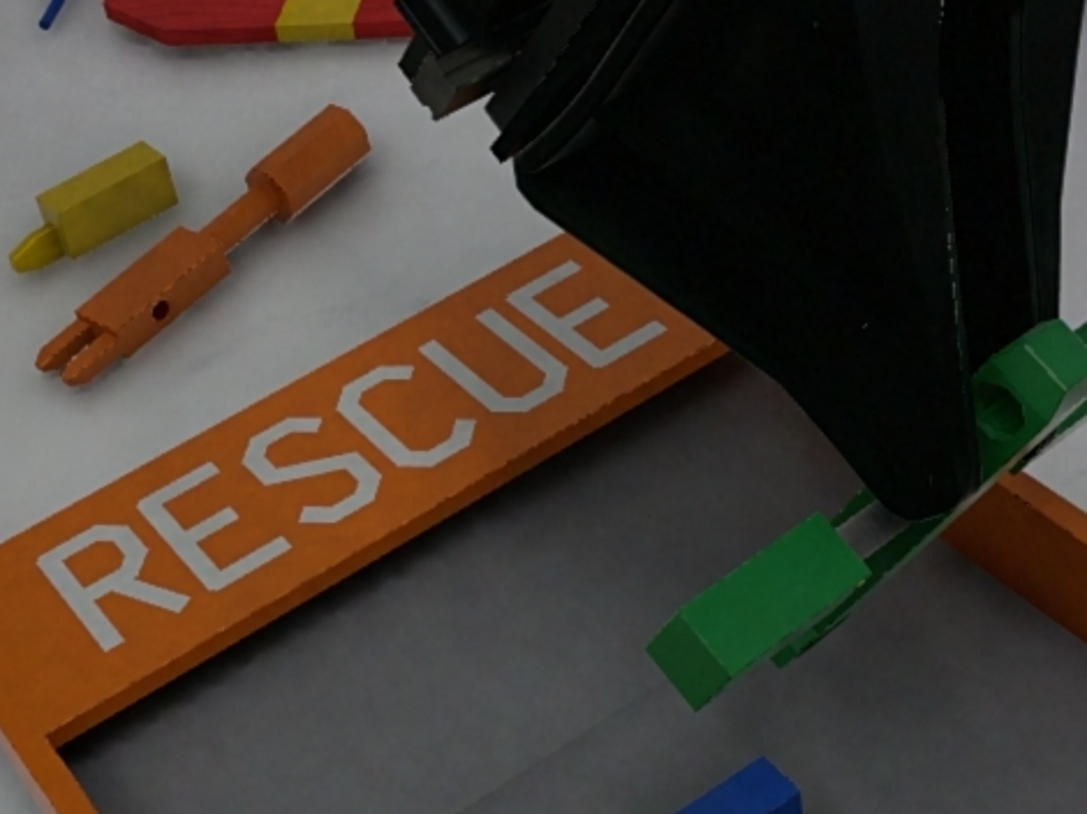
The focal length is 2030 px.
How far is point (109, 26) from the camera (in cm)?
65.6
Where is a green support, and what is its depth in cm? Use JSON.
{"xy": [1021, 389], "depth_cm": 27.8}
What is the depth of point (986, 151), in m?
0.278
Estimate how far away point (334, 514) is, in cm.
40.2
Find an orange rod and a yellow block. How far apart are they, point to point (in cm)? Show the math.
Orange rod: at (172, 278), depth ≈ 52.6 cm
Yellow block: at (116, 188), depth ≈ 55.6 cm
Offset across the image ≈ 3.3 cm
Depth offset = 55.6 - 52.6 = 3.0 cm
Total distance = sqrt(offset across the image^2 + depth offset^2) = sqrt(3.3^2 + 3.0^2) = 4.5 cm
